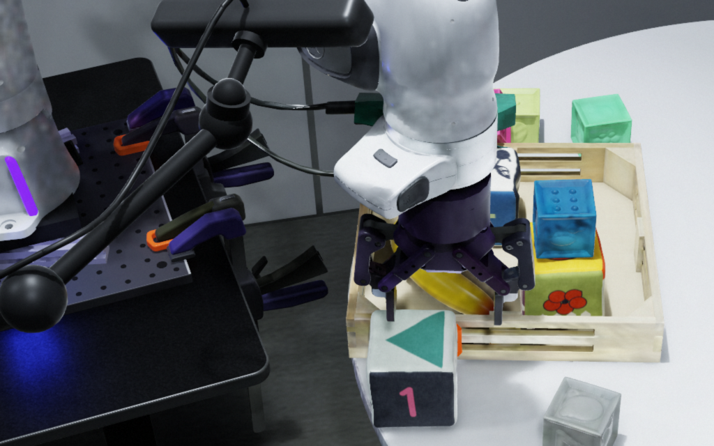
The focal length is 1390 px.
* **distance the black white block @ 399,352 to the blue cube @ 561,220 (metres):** 0.20
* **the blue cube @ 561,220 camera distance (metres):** 1.30
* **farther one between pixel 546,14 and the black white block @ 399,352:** pixel 546,14
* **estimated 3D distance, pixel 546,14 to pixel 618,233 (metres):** 1.07
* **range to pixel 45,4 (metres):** 2.30
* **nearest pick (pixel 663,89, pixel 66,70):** pixel 663,89
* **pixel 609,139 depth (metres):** 1.56
